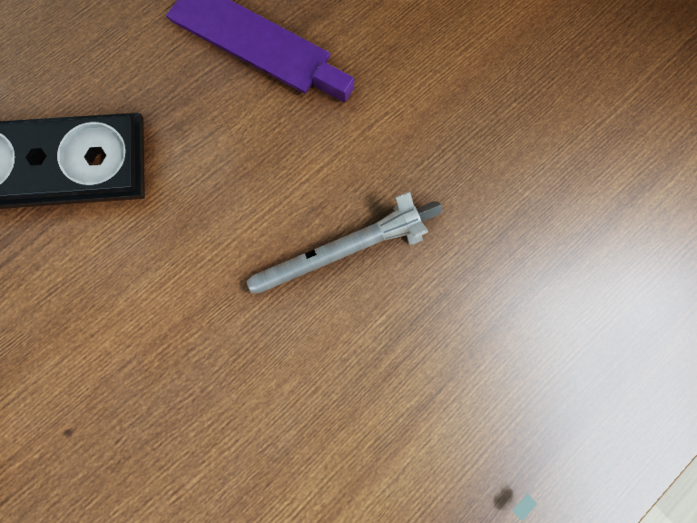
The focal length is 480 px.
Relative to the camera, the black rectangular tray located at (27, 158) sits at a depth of 12 in.
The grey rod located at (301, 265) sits 12 in from the camera.
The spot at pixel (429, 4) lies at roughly 14 in from the camera.
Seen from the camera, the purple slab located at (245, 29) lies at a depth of 13 in.
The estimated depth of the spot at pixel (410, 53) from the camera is 14 in.
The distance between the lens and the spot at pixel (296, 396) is 12 in.
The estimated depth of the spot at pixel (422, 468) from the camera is 12 in.
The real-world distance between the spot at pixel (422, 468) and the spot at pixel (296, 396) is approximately 4 in.
